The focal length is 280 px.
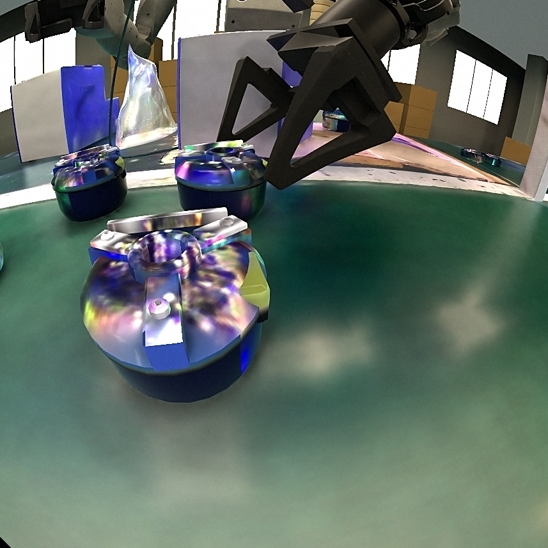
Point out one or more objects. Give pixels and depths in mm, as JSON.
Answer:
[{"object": "blue cylinder", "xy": [154, 327], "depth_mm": 61}, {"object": "clear plastic bag", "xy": [147, 107], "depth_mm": 345}]

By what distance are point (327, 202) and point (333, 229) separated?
45mm

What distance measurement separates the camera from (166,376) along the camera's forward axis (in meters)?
0.067

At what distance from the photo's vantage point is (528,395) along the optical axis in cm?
8.0

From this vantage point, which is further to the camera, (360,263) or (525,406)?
(360,263)

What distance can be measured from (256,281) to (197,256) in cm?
1.9

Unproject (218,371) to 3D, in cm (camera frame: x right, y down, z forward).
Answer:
(-1.6, 2.7, 7.4)

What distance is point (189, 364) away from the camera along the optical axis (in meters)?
0.064

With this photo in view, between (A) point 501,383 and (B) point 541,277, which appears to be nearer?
(A) point 501,383

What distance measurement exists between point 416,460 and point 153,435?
8.5cm

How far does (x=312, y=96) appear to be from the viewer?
0.114 m

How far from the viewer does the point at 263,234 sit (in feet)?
0.570

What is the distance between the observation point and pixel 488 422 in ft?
0.246

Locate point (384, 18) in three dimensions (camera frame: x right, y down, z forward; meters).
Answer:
(0.073, -0.172, 0.122)

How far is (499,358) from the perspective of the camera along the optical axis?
9.8 centimetres

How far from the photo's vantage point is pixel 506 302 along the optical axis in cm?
12.9

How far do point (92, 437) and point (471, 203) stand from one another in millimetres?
369
